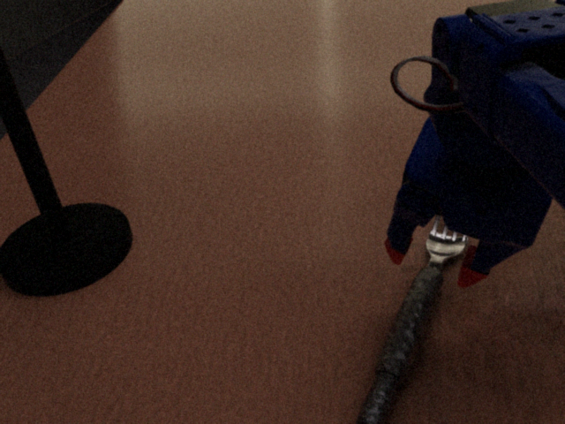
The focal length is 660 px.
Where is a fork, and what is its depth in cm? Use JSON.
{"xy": [407, 336], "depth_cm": 37.7}
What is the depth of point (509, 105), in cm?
19.8
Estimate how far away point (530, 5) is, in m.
0.239
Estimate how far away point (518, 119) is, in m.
0.193
